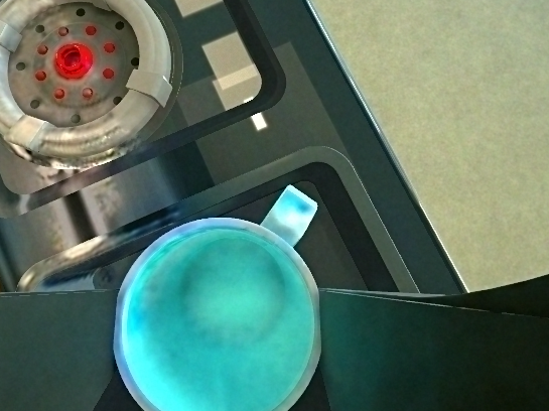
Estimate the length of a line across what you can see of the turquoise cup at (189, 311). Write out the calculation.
Physical size ≈ 5.9 cm
Endpoints: (115, 314), (319, 308)
Apparent size = √((319 - 115)² + (314 - 308)²) = 204 px
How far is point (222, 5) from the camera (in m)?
0.117
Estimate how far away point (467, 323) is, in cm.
2.3
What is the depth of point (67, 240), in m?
0.101
